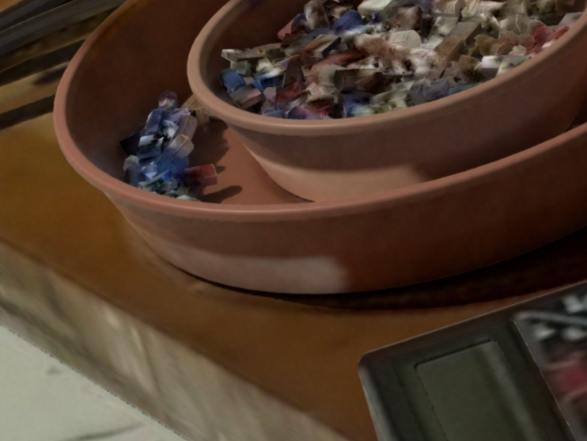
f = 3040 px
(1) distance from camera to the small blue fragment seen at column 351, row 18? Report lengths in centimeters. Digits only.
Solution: 72.8
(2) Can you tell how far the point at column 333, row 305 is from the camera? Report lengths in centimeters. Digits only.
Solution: 67.0
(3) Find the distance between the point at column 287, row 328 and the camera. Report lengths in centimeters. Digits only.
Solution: 66.6
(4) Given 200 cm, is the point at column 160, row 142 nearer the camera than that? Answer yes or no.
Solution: Yes.
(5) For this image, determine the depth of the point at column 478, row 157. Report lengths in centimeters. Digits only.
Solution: 68.6
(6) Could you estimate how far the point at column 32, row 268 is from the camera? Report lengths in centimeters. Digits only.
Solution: 72.7
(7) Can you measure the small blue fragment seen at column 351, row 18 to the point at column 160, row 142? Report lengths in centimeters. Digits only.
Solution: 5.4
